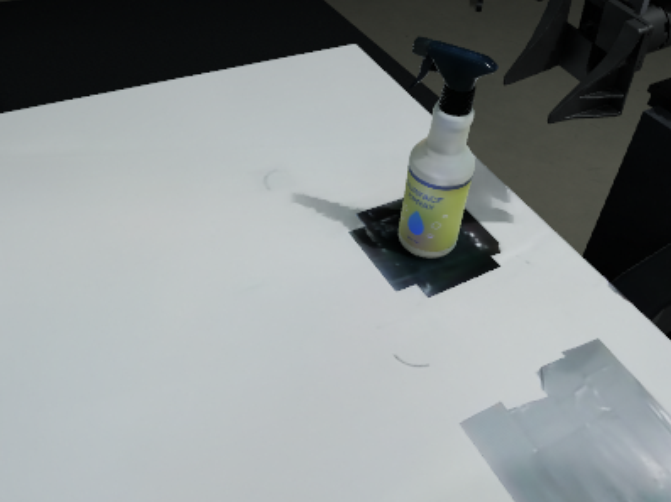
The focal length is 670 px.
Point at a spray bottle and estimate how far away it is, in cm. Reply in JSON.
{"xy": [431, 230], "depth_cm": 73.2}
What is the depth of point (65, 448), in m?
0.557
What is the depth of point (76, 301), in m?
0.671
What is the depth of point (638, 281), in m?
1.025
